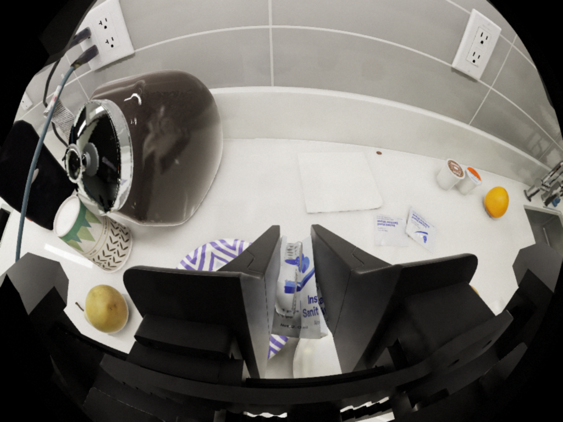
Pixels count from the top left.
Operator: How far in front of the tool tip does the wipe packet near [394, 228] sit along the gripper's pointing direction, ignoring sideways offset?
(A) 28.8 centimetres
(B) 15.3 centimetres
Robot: (B) 15.3 centimetres
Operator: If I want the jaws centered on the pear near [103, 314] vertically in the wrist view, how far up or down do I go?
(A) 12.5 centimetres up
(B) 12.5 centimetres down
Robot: (B) 12.5 centimetres down
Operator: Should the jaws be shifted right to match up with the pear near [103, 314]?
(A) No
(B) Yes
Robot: (A) No
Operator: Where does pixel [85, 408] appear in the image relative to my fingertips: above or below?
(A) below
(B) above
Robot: (A) below
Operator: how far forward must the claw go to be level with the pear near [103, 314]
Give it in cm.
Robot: 1.1 centimetres
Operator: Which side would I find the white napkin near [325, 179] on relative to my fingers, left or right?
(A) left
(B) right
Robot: (B) right
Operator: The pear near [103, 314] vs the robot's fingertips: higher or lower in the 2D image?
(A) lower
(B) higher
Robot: (A) lower
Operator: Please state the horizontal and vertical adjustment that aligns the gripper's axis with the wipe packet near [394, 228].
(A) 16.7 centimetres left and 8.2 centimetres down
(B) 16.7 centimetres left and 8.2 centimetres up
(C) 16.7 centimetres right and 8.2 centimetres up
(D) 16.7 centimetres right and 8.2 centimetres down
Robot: (D) 16.7 centimetres right and 8.2 centimetres down
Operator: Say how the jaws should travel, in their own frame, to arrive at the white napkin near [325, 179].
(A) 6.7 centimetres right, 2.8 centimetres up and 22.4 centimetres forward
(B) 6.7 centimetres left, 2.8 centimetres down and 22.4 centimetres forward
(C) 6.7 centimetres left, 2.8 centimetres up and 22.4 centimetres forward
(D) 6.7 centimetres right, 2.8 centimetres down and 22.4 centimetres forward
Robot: (D) 6.7 centimetres right, 2.8 centimetres down and 22.4 centimetres forward
